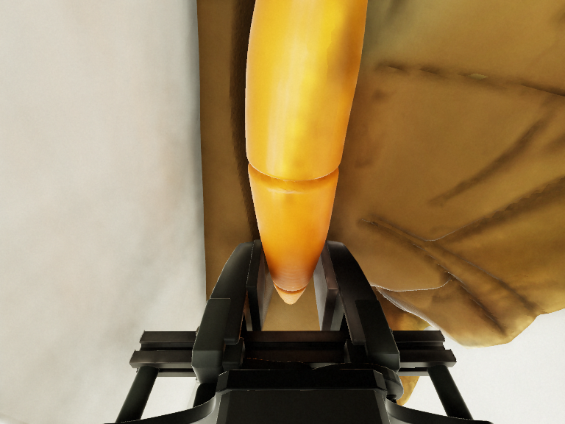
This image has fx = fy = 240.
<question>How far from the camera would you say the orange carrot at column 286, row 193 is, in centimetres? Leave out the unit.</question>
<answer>7.0</answer>
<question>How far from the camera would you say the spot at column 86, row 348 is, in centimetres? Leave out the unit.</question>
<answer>6.3</answer>
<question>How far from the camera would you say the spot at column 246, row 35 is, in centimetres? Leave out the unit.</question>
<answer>7.7</answer>
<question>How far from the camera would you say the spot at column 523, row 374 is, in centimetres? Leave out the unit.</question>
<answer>8.9</answer>
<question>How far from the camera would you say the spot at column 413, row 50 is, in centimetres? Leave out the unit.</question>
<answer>7.7</answer>
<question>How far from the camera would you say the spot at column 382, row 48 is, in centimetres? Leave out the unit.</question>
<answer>8.0</answer>
